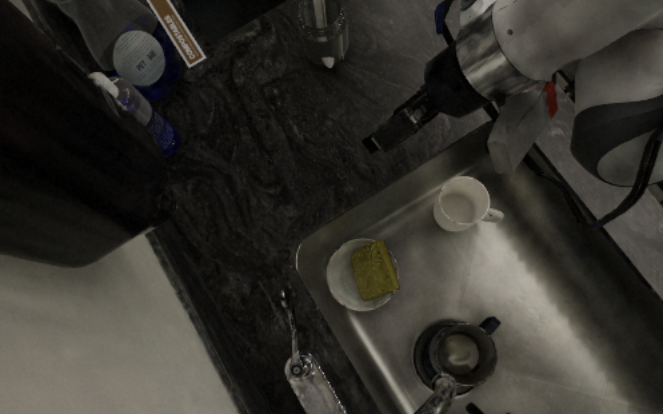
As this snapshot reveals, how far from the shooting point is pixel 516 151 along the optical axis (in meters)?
0.484

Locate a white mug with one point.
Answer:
[455, 213]

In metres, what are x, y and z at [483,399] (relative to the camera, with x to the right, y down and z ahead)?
(0.242, 0.307, 0.746)

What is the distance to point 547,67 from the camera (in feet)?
1.415

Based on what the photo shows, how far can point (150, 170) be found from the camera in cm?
34.6

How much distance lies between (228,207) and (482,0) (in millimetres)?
444

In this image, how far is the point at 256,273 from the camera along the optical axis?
2.266 feet

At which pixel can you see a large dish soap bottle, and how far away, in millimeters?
[123, 27], 641 millimeters

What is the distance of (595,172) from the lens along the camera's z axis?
417 mm

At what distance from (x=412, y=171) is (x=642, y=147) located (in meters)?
0.377

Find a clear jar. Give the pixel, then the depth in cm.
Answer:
[312,39], 70.7 cm

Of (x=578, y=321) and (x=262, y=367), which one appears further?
(x=578, y=321)

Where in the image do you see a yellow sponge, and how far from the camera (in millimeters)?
(372, 283), 769 millimeters

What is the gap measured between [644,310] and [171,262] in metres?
0.684

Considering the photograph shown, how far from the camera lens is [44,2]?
0.812 m

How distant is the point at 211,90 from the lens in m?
0.781

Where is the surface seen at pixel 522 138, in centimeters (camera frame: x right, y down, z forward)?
(19.8, -7.1, 49.2)

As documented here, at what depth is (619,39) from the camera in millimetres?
411

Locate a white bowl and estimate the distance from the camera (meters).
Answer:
(342, 259), 0.811 meters

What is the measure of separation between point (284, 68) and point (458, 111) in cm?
35.7

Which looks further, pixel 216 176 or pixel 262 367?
pixel 216 176
